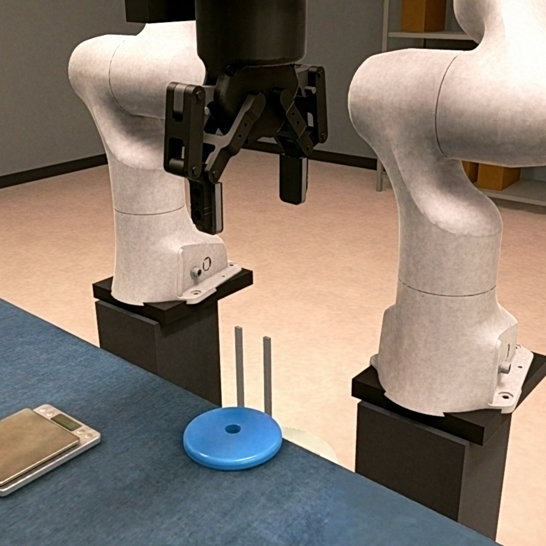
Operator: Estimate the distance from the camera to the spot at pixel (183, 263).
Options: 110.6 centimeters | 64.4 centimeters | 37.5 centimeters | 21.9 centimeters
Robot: 110.6 centimeters
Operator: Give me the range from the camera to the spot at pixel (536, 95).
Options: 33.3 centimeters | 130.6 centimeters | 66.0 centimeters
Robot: 66.0 centimeters
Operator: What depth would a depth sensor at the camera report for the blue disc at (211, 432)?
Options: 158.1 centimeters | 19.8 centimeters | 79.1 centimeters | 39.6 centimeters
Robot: 79.1 centimeters
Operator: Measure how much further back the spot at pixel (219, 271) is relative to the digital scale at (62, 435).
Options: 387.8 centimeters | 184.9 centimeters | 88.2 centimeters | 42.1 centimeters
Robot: 42.1 centimeters
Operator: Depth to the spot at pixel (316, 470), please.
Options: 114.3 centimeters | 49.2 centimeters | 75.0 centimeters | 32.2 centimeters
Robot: 75.0 centimeters
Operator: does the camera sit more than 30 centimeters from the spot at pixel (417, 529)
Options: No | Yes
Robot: Yes
